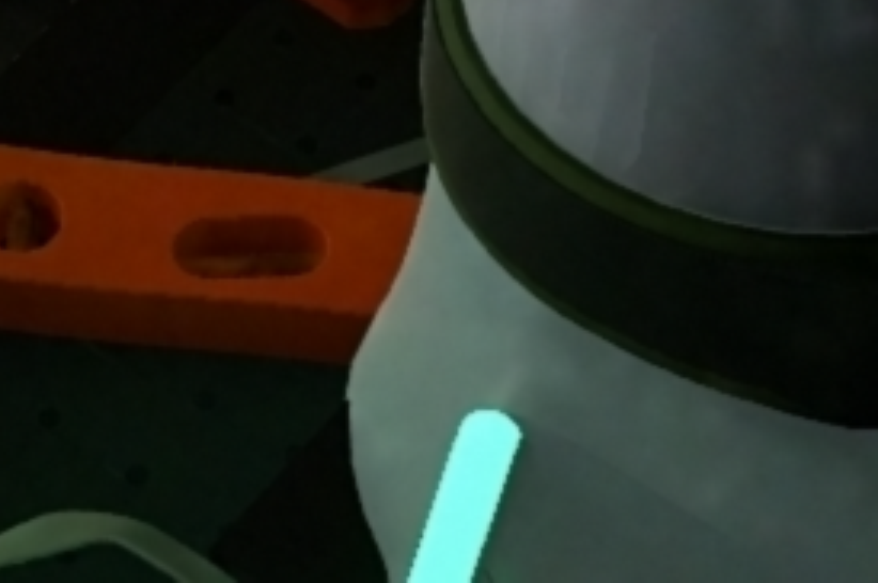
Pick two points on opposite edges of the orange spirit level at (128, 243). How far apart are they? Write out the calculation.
True span ≈ 4.3 cm
Endpoints: (117, 342), (138, 163)
Span in pixels = √((138 - 117)² + (342 - 163)²) = 180 px
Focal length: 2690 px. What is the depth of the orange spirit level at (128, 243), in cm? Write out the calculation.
Distance = focal length × true span / span in pixels = 2690 × 4.3 / 180 = 64.3 cm
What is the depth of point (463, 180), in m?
0.47
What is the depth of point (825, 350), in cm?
42.9
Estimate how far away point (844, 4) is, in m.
0.39
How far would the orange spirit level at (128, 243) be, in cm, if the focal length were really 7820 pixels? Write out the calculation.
Distance = focal length × true span / span in pixels = 7820 × 4.3 / 180 = 186.8 cm
